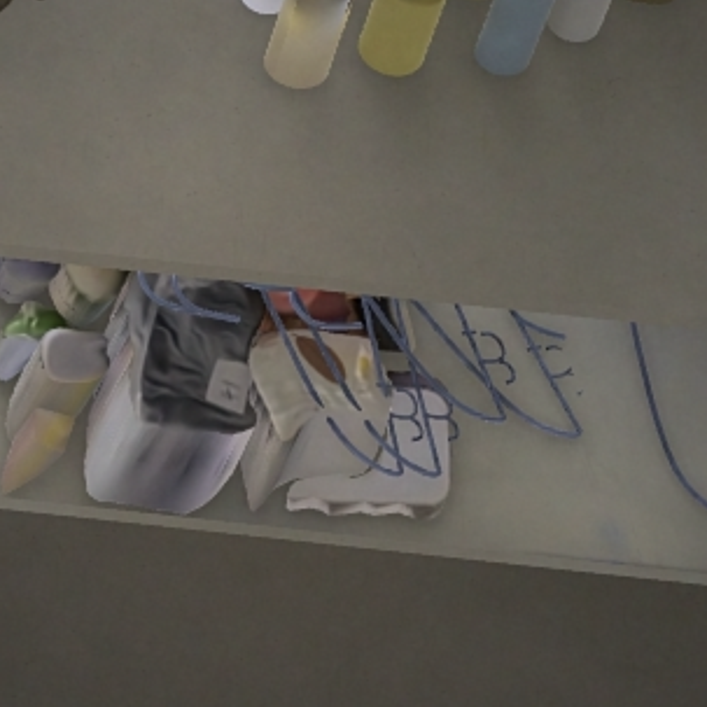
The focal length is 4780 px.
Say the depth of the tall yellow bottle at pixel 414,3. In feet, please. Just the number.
13.1

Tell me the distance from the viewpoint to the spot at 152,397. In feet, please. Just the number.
14.0

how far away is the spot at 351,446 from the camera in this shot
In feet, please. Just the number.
14.1

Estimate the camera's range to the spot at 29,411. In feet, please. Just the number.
14.0

